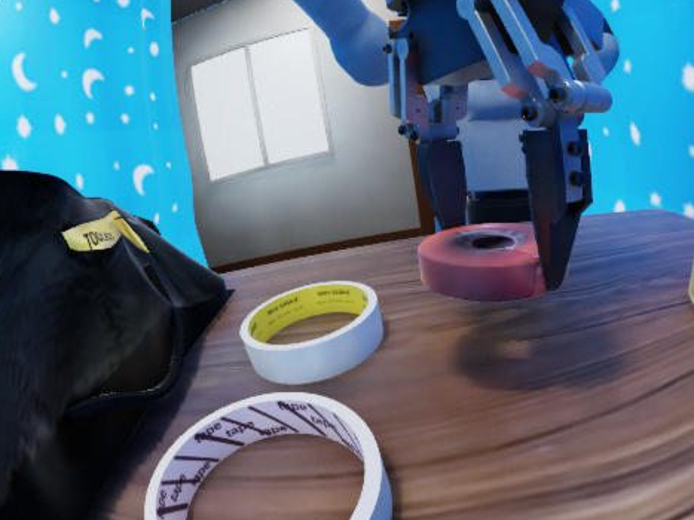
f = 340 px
[request] Could you work out the distance between the red tape roll near <451, 268> and the point at <164, 355>?
[A] 5 cm
[B] 10 cm
[C] 42 cm
[D] 20 cm
[reply] D
[request] Is the point at <418, 513> further away from the camera than the point at <347, 348>?
[A] Yes
[B] No
[reply] B
[request] Give the 3D distance separating the point at <347, 348> and the white tape roll near <165, 501>.
[A] 12 cm
[B] 56 cm
[C] 26 cm
[reply] A
